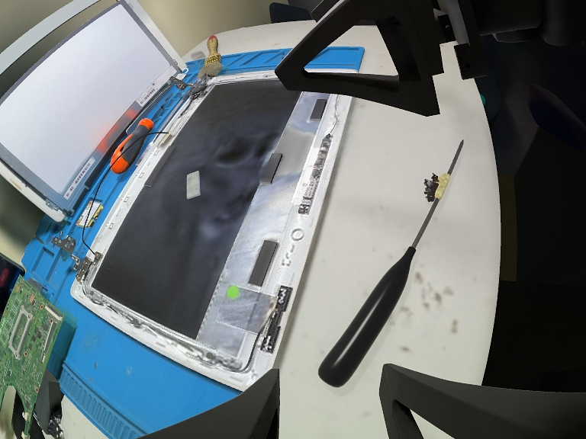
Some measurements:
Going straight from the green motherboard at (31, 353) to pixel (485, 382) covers 752mm.
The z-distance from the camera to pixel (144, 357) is 159mm.
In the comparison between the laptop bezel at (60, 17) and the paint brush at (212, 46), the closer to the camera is the laptop bezel.
